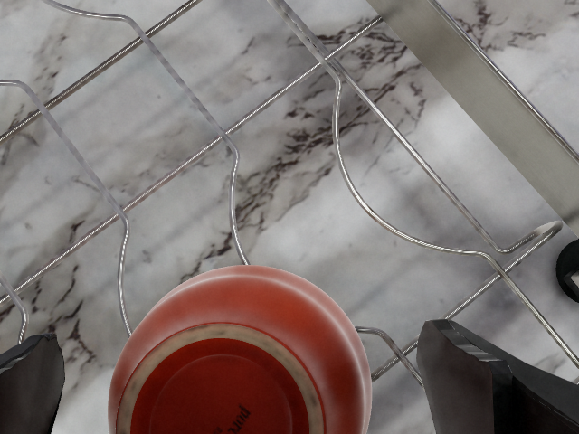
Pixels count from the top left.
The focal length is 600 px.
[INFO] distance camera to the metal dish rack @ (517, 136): 163 millimeters
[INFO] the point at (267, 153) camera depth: 229 millimeters
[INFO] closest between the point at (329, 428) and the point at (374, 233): the point at (329, 428)
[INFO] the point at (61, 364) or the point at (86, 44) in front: the point at (61, 364)
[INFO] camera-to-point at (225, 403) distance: 113 millimeters
